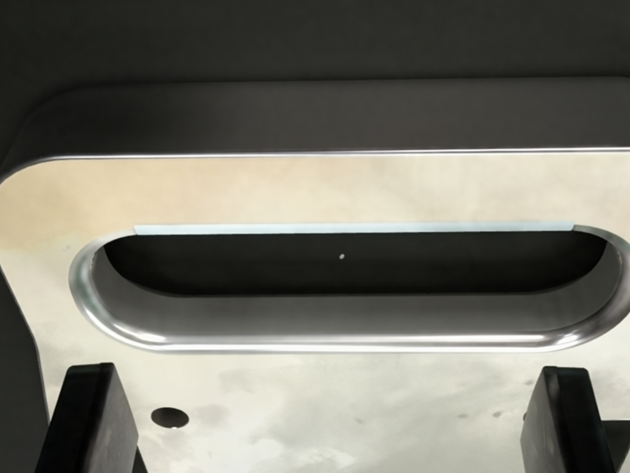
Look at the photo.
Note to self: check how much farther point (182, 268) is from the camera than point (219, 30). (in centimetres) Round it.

4 cm

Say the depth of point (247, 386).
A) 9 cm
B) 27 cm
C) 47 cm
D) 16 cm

D

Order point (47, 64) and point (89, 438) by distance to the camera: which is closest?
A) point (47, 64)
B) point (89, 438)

B

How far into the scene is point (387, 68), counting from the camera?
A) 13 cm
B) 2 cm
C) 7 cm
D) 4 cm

A

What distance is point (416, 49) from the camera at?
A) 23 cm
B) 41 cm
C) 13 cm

C

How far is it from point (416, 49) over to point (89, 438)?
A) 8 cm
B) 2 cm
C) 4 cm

A

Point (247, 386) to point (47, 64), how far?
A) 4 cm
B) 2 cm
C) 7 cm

C

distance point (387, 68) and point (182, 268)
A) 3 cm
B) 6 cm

B

